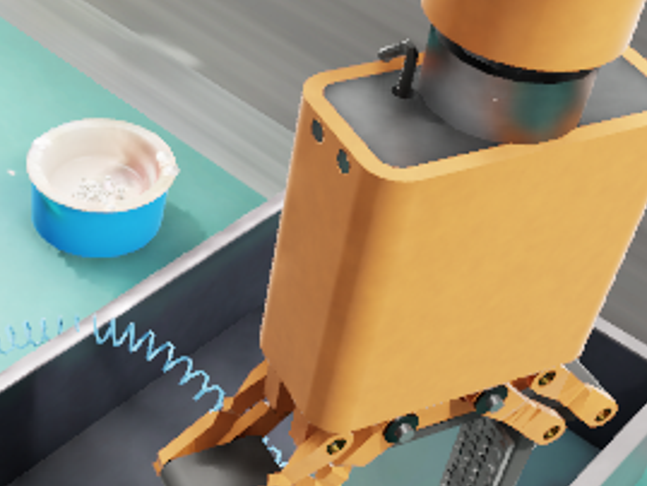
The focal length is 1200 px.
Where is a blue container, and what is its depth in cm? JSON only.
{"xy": [116, 162], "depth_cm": 74.8}
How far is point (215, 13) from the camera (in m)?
0.943
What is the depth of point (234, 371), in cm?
65.3
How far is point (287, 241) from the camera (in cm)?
28.3
